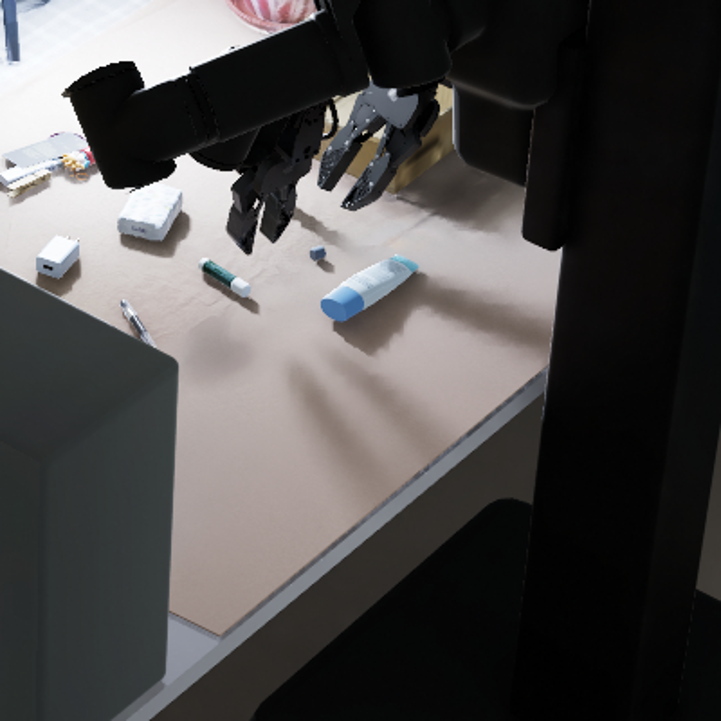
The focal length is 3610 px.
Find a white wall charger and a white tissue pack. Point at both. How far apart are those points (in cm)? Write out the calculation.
White wall charger: pixel (51, 264), depth: about 422.2 cm
White tissue pack: pixel (148, 222), depth: about 429.6 cm
Gap across the image: about 11.7 cm
Depth gap = 429.6 - 422.2 = 7.4 cm
Distance = sqrt(gap across the image^2 + depth gap^2) = sqrt(11.7^2 + 7.4^2) = 13.8 cm
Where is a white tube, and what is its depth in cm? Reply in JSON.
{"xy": [377, 283], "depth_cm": 424.2}
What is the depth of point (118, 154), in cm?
369.3
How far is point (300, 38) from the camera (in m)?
3.69
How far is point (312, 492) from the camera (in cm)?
397.3
